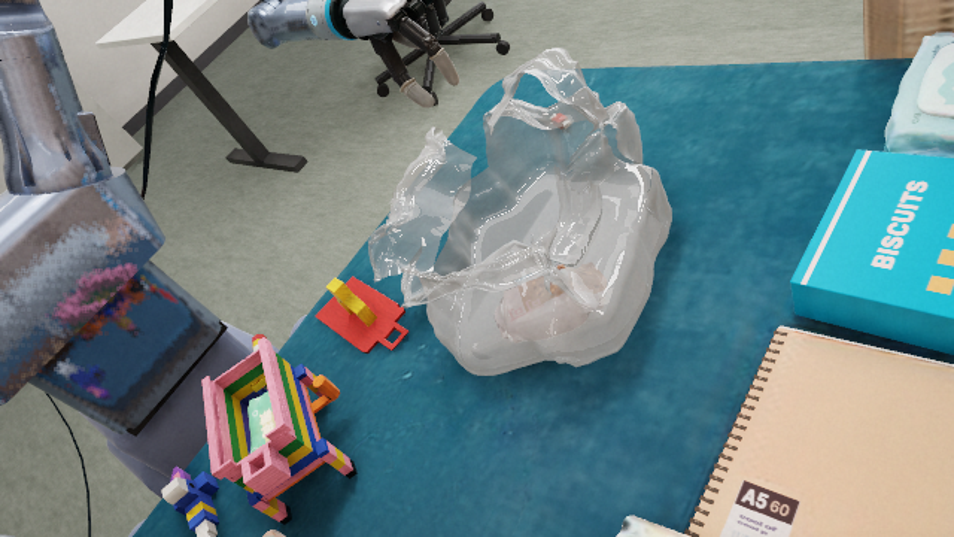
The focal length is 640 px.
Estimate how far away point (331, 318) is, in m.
0.82
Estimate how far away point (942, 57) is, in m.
0.60
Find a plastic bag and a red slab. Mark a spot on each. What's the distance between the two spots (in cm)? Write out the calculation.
Plastic bag: at (510, 282), depth ≈ 54.6 cm
Red slab: at (358, 305), depth ≈ 76.1 cm
Gap across the image ≈ 17.3 cm
Depth gap = 76.1 - 54.6 = 21.5 cm
Straight-line distance = √(gap across the image² + depth gap²) = √(17.3² + 21.5²) = 27.6 cm
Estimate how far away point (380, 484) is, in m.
0.63
